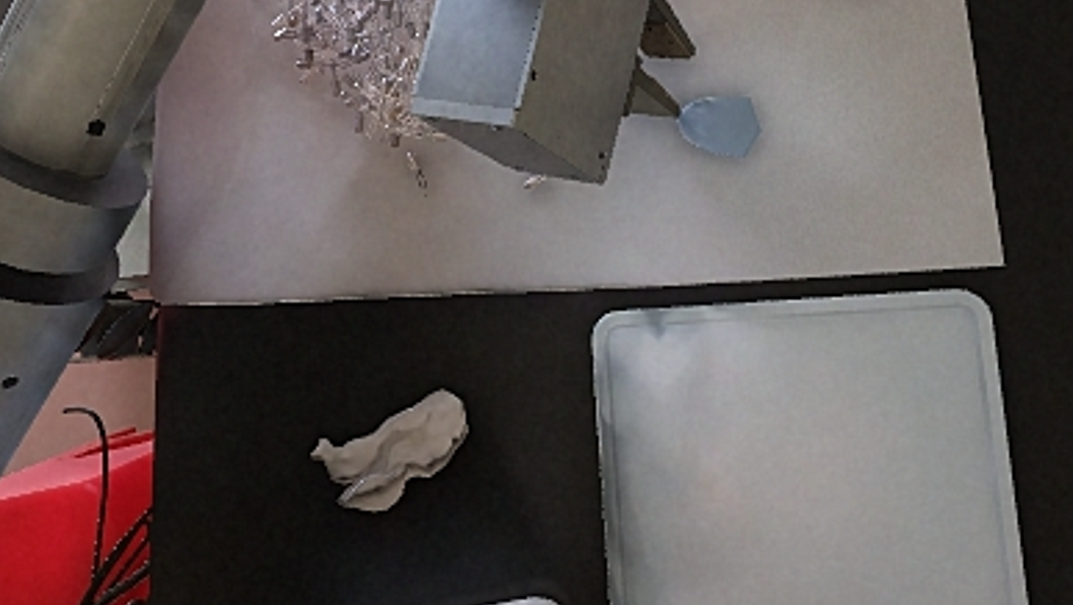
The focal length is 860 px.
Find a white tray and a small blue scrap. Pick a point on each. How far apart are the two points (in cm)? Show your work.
White tray: pixel (744, 492), depth ≈ 42.5 cm
Small blue scrap: pixel (716, 126), depth ≈ 43.6 cm
Difference in the image plane ≈ 18.4 cm
Depth difference = 43.6 − 42.5 = 1.1 cm
Total distance = √(difference in the image plane² + depth difference²) = √(18.4² + 1.1²) = 18.4 cm
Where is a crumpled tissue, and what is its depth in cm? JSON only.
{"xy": [431, 445], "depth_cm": 44.8}
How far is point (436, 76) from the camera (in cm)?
29.7
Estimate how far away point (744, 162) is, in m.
0.440
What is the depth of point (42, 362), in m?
0.194
